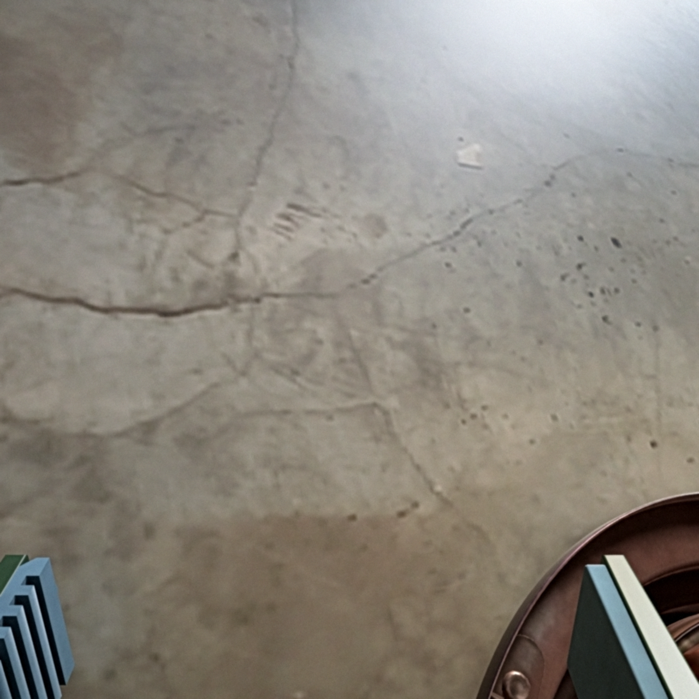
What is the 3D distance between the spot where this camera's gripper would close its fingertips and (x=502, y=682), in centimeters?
7.0

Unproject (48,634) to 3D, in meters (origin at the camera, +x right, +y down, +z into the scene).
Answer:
(-0.048, 0.046, 0.112)

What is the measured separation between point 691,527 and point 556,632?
56 mm

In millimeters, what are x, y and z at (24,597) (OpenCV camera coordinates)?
(-48, 37, 103)

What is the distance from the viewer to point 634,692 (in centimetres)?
9.1

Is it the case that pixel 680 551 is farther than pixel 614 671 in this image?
Yes

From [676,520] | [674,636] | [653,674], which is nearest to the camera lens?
[653,674]

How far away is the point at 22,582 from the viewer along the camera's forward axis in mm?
106

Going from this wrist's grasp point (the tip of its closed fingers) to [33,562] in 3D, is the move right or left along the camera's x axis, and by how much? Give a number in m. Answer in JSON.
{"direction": "left", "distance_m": 0.044}

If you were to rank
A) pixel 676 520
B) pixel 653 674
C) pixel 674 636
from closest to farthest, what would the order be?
pixel 653 674 < pixel 674 636 < pixel 676 520

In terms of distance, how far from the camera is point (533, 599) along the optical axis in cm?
16.7

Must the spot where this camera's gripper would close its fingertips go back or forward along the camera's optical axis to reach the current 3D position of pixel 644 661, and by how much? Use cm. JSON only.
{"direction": "back", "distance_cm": 2.2}

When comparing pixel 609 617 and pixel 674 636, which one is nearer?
pixel 609 617

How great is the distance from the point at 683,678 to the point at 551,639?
86 millimetres

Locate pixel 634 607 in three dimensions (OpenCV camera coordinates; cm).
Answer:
(4.1, 3.7, 10.1)

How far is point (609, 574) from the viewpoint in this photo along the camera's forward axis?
10.8cm

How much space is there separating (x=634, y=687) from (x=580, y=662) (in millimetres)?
22

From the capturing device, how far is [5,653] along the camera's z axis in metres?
0.097

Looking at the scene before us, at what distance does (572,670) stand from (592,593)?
0.019 meters

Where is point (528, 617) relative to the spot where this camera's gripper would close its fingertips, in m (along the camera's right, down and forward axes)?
(0.050, 0.022, 0.056)

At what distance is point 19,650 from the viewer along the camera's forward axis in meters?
0.102

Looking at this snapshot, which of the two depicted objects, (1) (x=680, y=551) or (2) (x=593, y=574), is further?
(1) (x=680, y=551)

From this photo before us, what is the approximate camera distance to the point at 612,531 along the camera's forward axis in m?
0.189

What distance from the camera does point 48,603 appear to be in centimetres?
11.0

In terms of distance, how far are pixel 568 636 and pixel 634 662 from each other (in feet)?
0.282

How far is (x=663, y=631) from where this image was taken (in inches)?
3.81
